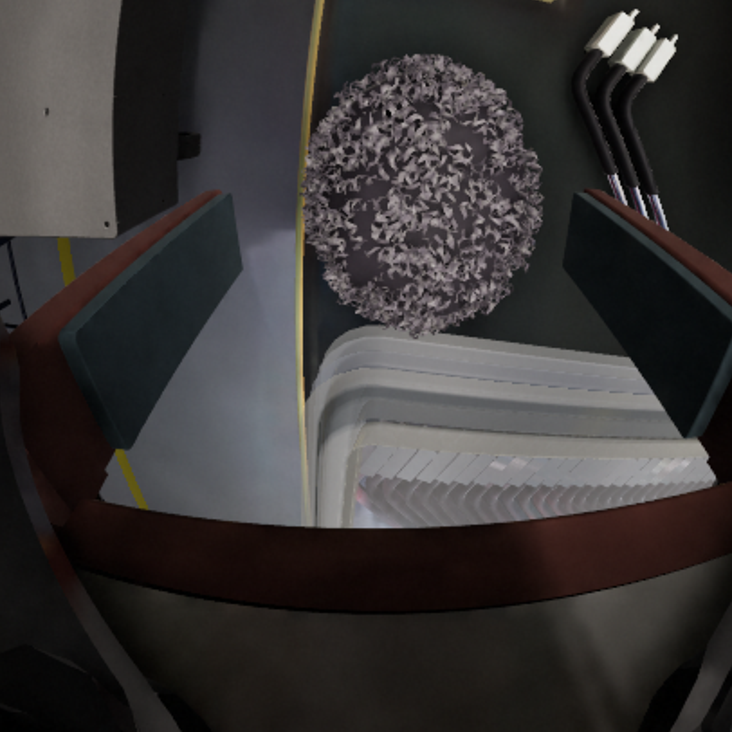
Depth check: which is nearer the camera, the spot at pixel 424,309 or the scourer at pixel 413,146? scourer at pixel 413,146
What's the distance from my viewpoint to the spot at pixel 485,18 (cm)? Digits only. 10.8
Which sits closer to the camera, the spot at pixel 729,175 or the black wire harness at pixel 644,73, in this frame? black wire harness at pixel 644,73
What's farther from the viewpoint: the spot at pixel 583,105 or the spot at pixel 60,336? spot at pixel 583,105
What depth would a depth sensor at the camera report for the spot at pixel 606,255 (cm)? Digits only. 7.1
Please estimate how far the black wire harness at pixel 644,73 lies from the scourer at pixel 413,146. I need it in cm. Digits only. 9.0
